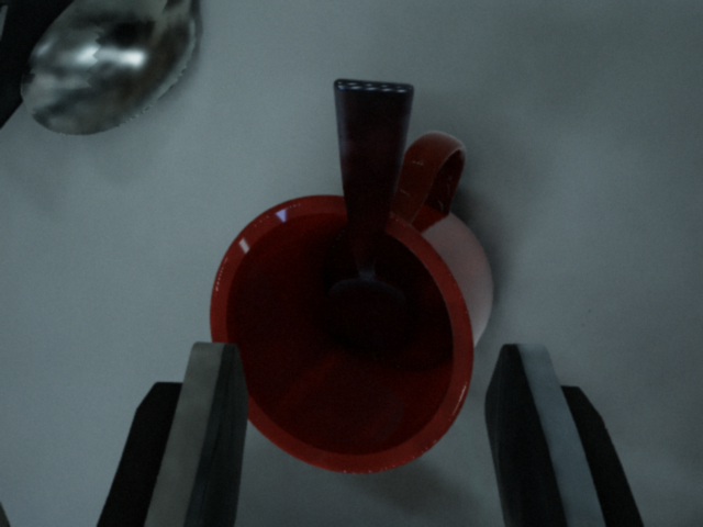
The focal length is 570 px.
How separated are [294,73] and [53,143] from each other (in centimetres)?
15.5

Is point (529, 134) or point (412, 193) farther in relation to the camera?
point (529, 134)

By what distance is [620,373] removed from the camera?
0.228 metres

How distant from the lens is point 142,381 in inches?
12.79

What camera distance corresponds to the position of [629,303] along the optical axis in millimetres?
223

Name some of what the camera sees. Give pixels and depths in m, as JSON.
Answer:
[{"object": "metal utensil", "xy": [364, 320], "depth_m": 0.252}]

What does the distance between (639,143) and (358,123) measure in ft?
0.467

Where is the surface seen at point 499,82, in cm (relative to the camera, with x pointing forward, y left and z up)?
(22.8, -5.9, 7.2)

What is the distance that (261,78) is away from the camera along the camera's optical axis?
26.6 cm

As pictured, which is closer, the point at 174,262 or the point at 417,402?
the point at 417,402

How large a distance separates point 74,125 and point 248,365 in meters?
0.156

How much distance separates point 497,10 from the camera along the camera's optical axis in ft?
0.734

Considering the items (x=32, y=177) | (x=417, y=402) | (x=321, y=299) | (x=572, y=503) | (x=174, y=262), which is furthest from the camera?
(x=32, y=177)

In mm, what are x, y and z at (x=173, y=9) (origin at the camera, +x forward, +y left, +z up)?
(276, 86, 122)

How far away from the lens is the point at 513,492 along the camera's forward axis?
83 mm

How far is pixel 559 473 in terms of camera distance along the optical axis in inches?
2.96

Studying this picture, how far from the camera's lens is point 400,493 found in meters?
0.274

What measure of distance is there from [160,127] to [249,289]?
0.428 feet
